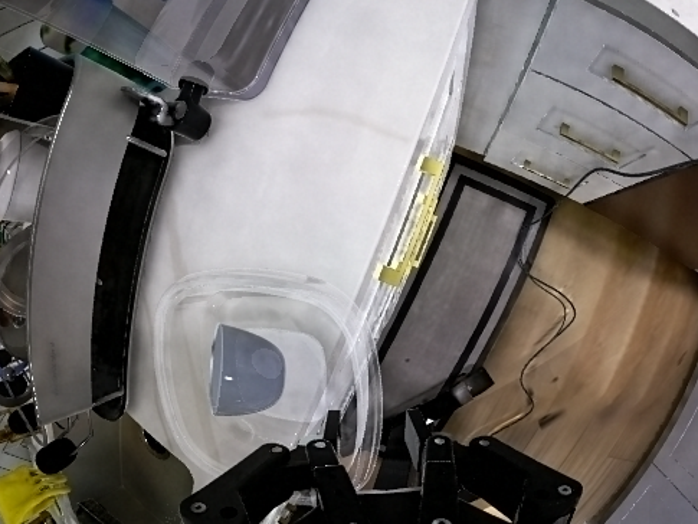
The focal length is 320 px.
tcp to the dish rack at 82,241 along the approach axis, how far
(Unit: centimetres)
Approximately 0.5cm
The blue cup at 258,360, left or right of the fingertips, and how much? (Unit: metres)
Left: 0.070m
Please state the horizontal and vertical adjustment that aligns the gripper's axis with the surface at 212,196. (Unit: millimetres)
Left: 128mm and up: 147mm
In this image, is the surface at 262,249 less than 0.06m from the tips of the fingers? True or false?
False
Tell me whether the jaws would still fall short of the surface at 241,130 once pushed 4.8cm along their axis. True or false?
True
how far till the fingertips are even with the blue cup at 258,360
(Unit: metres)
Approximately 0.017m
